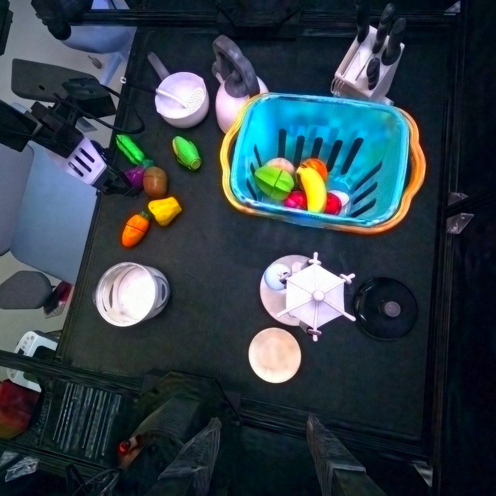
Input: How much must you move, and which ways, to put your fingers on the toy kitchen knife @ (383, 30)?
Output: right by 15.8 cm / up by 34.9 cm / forward by 22.2 cm
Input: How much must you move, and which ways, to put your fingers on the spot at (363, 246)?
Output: right by 20.3 cm / up by 5.9 cm / forward by 28.9 cm
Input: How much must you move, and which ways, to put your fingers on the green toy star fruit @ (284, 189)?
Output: right by 3.8 cm / up by 16.2 cm / forward by 26.8 cm
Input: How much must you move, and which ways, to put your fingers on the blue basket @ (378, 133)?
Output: right by 18.0 cm / up by 24.1 cm / forward by 24.6 cm
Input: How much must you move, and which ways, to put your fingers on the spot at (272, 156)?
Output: right by 1.9 cm / up by 23.6 cm / forward by 32.8 cm
